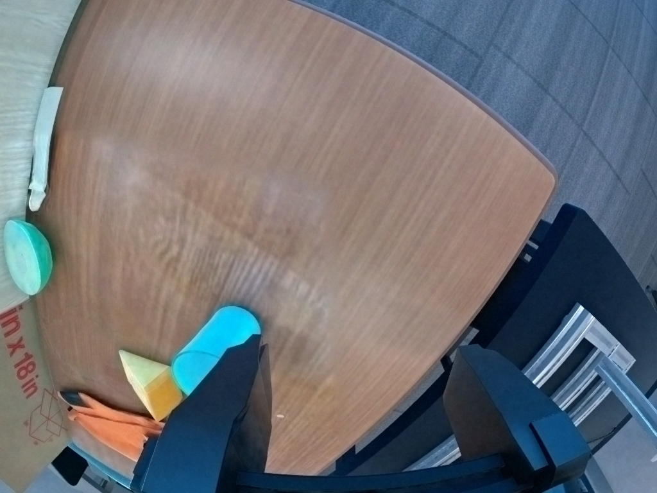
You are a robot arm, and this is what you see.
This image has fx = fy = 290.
Query: Depth estimate for the orange bag near [129, 435], please. (in m)
Result: approximately 0.230 metres
Query: what depth is pixel [149, 216] at
(in m)
Result: approximately 0.156 metres
Query: For this image, determine the depth of pixel [318, 361]. (in m)
Result: approximately 0.188 metres
